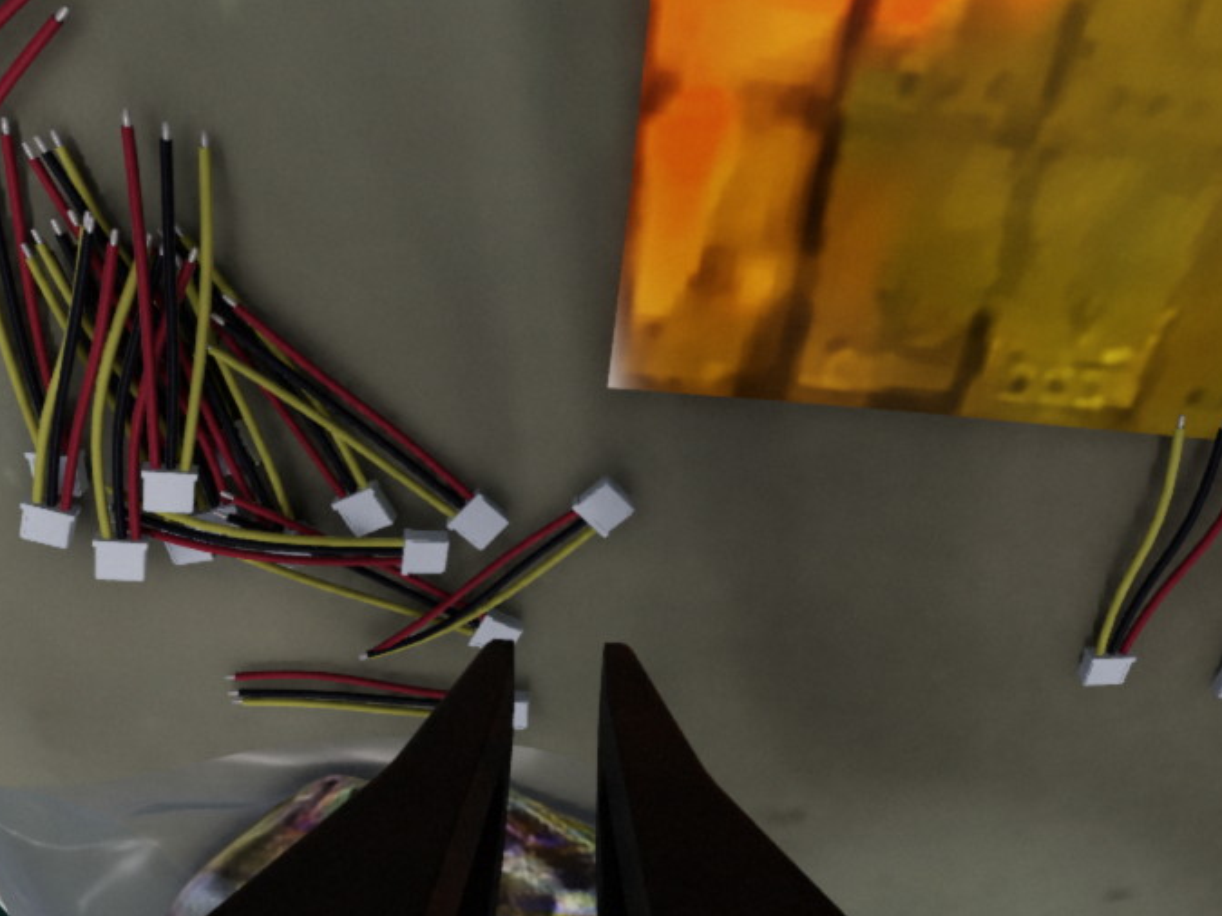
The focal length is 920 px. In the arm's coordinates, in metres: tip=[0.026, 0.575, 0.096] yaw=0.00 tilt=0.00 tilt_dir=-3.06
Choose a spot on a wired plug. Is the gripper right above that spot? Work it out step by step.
Wired plug: at (160, 493)
Spot straight below the gripper: (565, 552)
Offset right in the picture ~ -0.054 m
Offset up in the picture ~ 0.014 m
Picture right, in the arm's axes = (cos(yaw), sin(yaw)) = (cos(0.00), sin(0.00)) = (1.000, 0.000)
Picture up, in the arm's axes = (-sin(yaw), cos(yaw)) = (0.000, 1.000)
Move = offset right * picture right + offset up * picture up = -0.054 * (1.000, 0.000) + 0.014 * (0.000, 1.000) = (-0.054, 0.014) m
Target = tip + move = (0.026, 0.575) + (-0.054, 0.014) = (-0.028, 0.589) m
Length of the move = sqrt((-0.054)**2 + 0.014**2) = 0.056 m
Lined up (within 0.02 m)? 0.056 >= 0.02, so no
